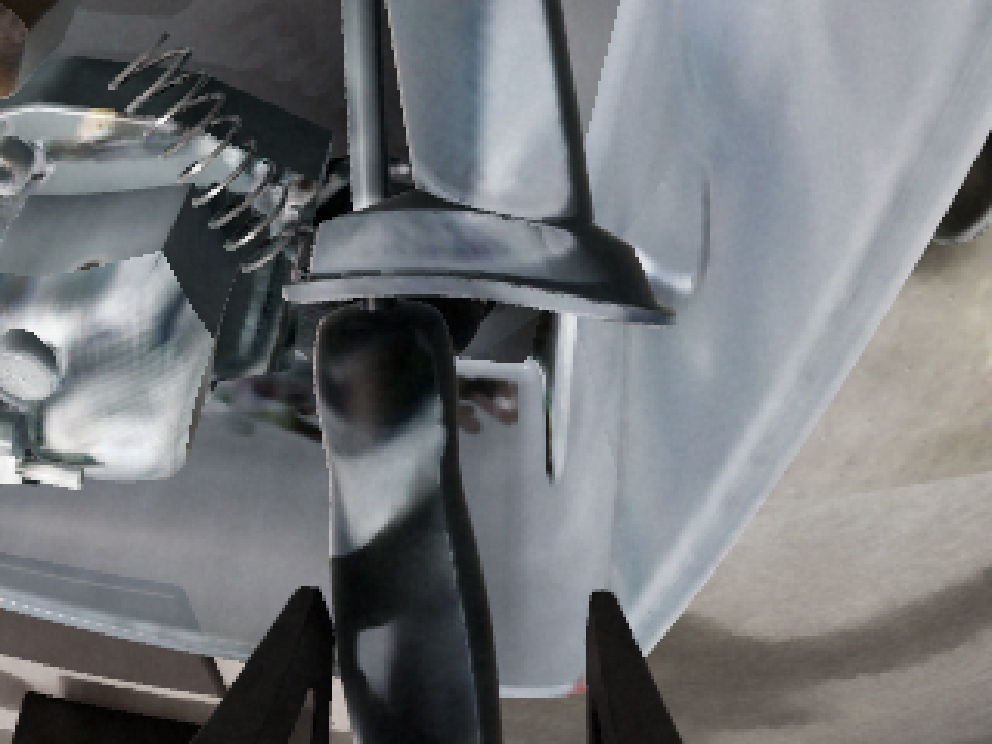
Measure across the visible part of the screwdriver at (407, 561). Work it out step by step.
Actual size ≈ 2.3 cm
Edge pixels: (328, 571), (480, 552)
Size in the image = √((480 - 328)² + (571 - 552)²) = 153 px
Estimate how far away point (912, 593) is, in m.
0.844
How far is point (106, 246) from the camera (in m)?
0.119
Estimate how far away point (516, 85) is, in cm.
9.2
